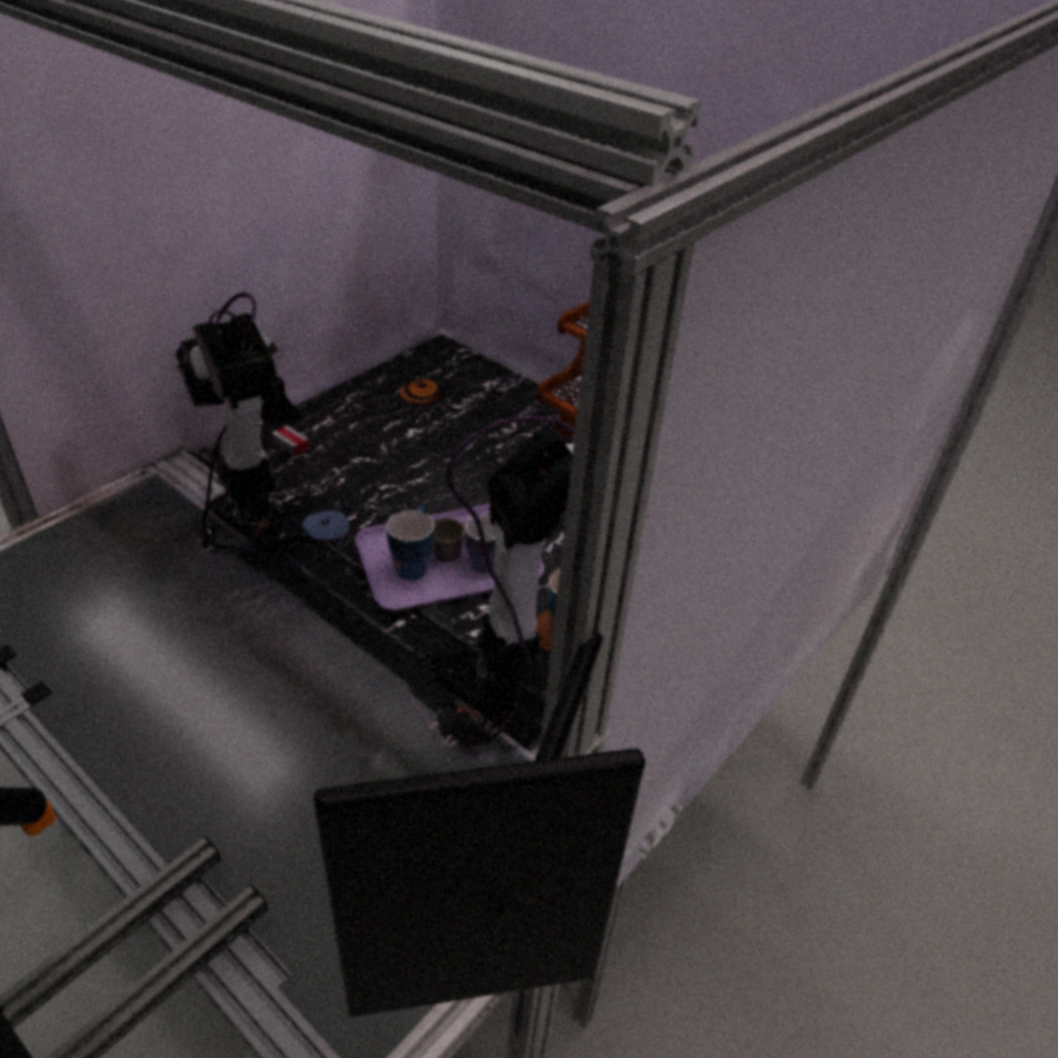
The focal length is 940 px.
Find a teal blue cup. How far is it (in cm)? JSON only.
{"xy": [408, 533], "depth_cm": 166.6}
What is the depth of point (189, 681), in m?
1.477
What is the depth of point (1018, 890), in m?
2.054
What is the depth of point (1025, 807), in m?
2.214
